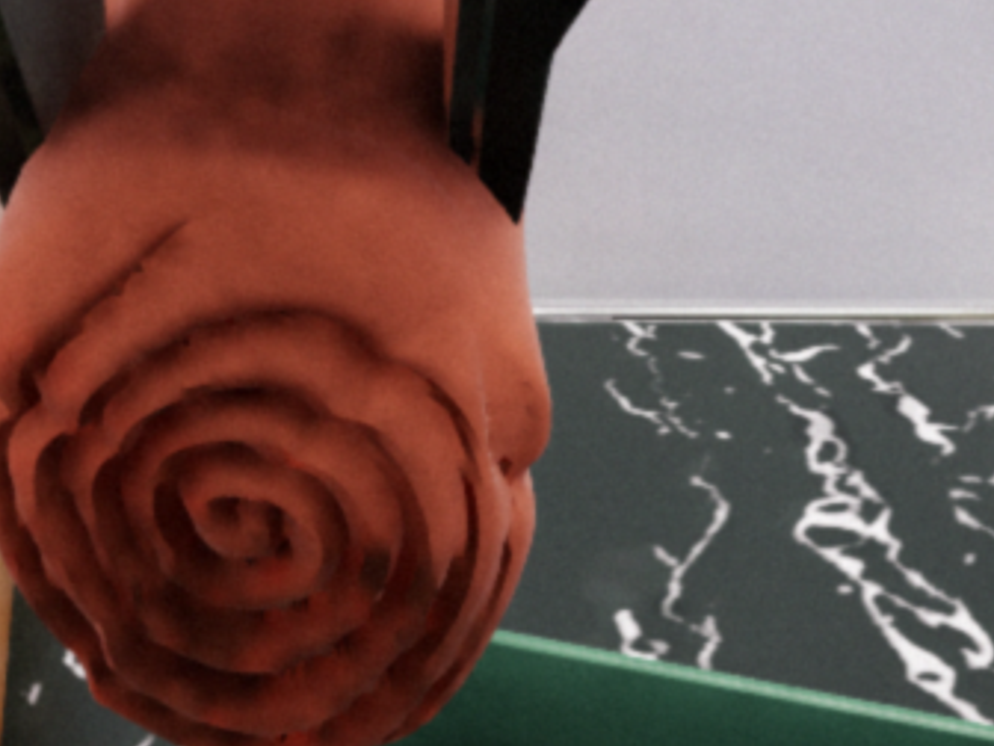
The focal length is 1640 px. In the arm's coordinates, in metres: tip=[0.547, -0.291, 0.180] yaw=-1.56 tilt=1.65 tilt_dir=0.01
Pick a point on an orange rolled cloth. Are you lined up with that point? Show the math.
Orange rolled cloth: at (315, 472)
Where the gripper would land if it went straight down: below the picture
Error right in the picture ~ 0.006 m
Error up in the picture ~ 0.006 m
Picture right, in the arm's axes = (cos(yaw), sin(yaw)) = (cos(-1.56), sin(-1.56)) = (0.011, -1.000)
Picture up, in the arm's axes = (-sin(yaw), cos(yaw)) = (1.000, 0.011)
Move = error right * picture right + error up * picture up = 0.006 * (0.011, -1.000) + 0.006 * (1.000, 0.011) = (0.006, -0.006) m
New position = tip + move = (0.547, -0.291) + (0.006, -0.006) = (0.553, -0.297) m
Distance to move = sqrt(0.006**2 + (-0.006)**2) = 0.008 m
Lined up (within 0.02 m)? 0.008 < 0.02, so yes
